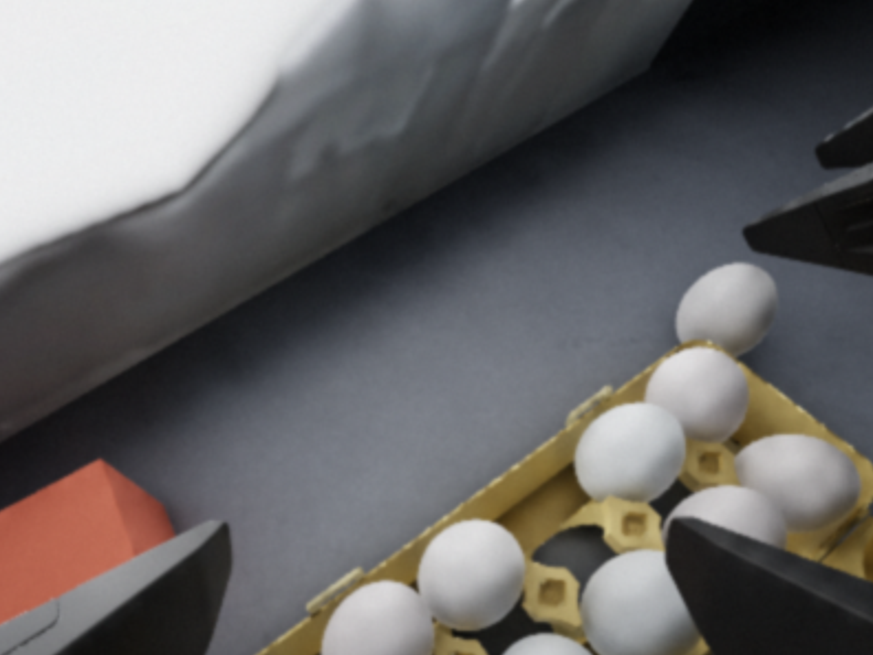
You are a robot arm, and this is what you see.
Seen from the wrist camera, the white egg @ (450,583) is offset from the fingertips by 0.9 centimeters to the right.
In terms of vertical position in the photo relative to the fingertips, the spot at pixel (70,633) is further down.
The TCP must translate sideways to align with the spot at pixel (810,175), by 25.6 centimeters to the right.
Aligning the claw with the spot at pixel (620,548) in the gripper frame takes 7.7 centimeters to the right and 5.6 centimeters down.
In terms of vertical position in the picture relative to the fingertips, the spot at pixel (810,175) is further up.
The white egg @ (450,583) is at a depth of 19.2 centimeters.
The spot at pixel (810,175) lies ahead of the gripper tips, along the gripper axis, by 27.5 centimeters.
